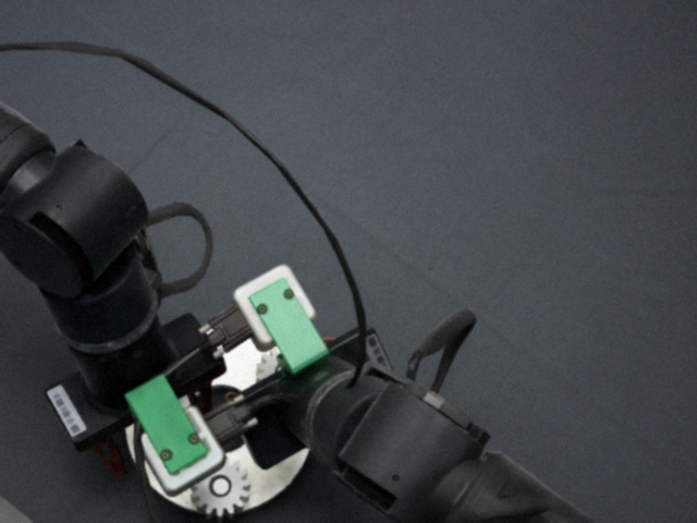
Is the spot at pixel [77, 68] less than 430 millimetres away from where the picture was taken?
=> no
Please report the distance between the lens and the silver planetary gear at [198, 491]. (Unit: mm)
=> Roughly 869 millimetres.
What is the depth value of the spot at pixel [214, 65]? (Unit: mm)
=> It's about 1021 millimetres away.
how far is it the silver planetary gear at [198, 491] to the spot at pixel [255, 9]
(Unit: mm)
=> It comes to 408 millimetres.
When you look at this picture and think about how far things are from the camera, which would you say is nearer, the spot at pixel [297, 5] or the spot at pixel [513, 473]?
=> The spot at pixel [513, 473], by the look of it.
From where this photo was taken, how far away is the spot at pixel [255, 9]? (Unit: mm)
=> Close to 1043 millimetres.
